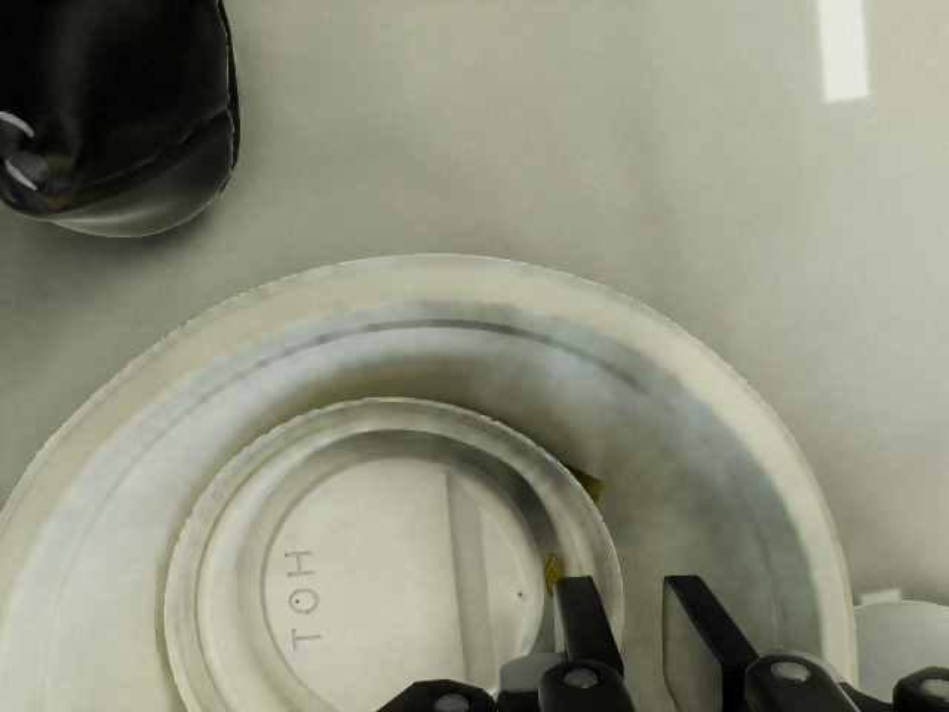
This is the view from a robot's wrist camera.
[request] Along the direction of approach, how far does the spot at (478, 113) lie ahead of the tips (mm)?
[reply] 38 millimetres
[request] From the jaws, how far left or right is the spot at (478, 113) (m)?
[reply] Left by 0.028 metres
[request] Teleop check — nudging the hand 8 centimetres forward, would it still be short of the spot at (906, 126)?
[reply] No
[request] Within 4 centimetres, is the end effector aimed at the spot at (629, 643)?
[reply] Yes
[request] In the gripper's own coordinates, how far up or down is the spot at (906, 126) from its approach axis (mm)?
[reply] Up by 99 millimetres
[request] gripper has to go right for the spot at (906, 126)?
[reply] Yes
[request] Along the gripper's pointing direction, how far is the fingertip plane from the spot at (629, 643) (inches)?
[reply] 1.3 inches
